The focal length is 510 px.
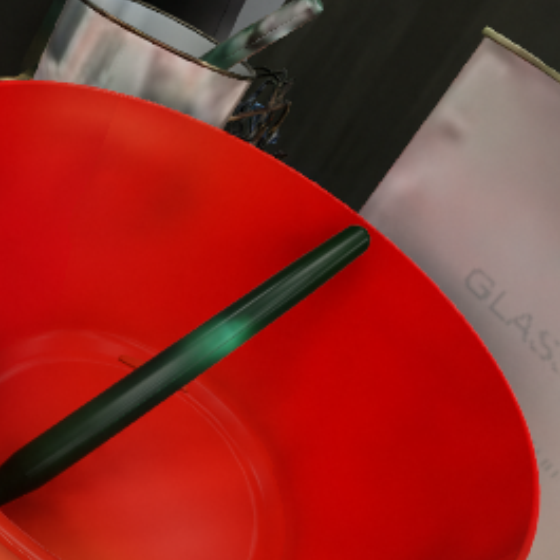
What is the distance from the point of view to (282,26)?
0.427ft

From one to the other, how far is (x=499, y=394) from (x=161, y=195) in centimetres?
10.9

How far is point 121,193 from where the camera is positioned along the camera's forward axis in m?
0.141

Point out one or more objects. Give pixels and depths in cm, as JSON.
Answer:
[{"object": "pen", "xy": [288, 22], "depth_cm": 12.9}, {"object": "dark green rod", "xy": [153, 387], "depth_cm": 11.0}]

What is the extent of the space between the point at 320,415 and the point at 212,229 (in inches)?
2.65

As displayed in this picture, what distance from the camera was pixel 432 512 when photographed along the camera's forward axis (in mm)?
103

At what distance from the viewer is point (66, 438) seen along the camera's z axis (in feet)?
0.326

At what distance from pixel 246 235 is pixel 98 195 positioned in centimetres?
4.8

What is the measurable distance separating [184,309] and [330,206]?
0.193ft

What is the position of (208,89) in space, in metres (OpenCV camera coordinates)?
(-0.022, -0.057, 0.145)

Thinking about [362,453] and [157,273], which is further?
[157,273]

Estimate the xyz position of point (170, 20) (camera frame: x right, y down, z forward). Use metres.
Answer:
(-0.046, -0.106, 0.186)

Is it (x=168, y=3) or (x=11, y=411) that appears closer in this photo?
(x=11, y=411)

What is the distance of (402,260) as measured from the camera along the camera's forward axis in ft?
0.479

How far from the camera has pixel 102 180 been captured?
0.135 metres

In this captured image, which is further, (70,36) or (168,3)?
(168,3)

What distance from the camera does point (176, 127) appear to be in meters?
0.137

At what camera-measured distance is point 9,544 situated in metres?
0.032
